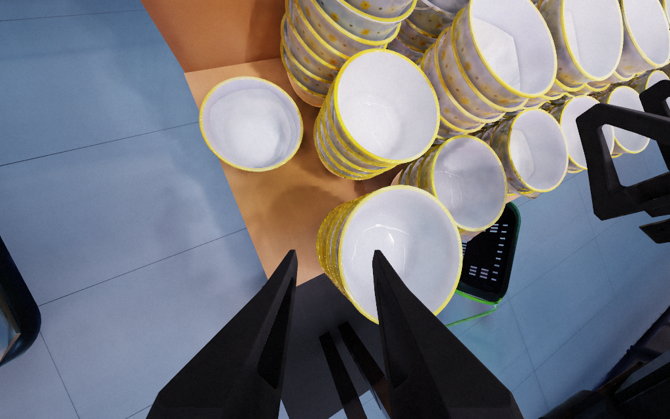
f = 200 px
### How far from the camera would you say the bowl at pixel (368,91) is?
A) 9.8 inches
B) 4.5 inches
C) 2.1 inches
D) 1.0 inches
A) 9.8 inches

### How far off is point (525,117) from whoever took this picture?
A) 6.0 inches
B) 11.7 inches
B) 11.7 inches

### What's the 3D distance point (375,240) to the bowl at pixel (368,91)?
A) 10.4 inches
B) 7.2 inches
B) 7.2 inches

